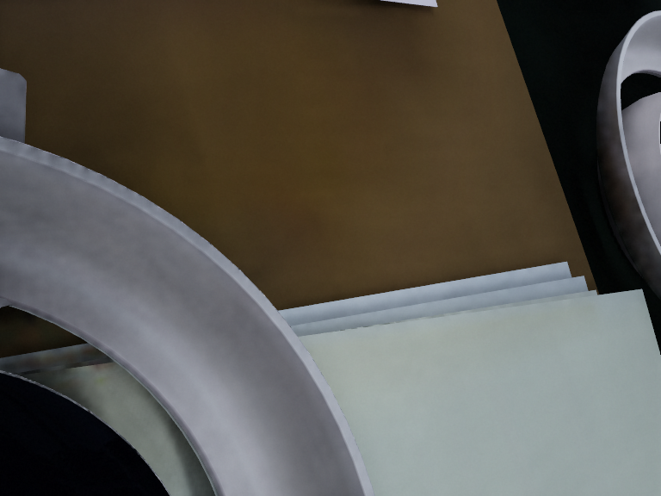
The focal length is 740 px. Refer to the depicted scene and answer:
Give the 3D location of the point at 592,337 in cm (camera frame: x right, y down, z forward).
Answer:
(8.0, 2.7, 22.7)

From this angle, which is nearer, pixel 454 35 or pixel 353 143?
pixel 353 143

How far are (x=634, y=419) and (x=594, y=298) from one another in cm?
3.9

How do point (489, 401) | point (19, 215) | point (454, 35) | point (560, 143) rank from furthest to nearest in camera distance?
point (560, 143) > point (454, 35) > point (489, 401) > point (19, 215)

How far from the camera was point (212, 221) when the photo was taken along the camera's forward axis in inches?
6.73

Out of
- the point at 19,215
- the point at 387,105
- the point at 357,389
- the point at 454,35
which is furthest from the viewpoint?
the point at 454,35

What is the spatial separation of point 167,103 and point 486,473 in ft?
0.391

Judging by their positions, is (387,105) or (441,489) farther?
(387,105)

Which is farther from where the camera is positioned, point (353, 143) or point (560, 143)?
point (560, 143)

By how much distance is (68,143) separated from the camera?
0.156 metres

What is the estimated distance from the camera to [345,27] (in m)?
0.214

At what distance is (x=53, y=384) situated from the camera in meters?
0.131

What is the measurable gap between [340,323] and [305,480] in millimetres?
50

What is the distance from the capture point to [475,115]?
0.239 metres

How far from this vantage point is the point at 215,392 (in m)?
0.132

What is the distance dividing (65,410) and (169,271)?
30 mm

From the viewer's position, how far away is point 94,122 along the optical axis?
160mm

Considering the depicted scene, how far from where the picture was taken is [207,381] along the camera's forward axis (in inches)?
5.17

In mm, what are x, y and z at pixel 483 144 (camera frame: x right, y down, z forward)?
(49, -33, 237)

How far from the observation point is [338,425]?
126 mm

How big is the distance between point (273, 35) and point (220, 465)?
4.58 inches

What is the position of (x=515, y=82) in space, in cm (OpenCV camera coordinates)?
(6.4, -5.7, 25.7)

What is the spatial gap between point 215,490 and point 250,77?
104 millimetres
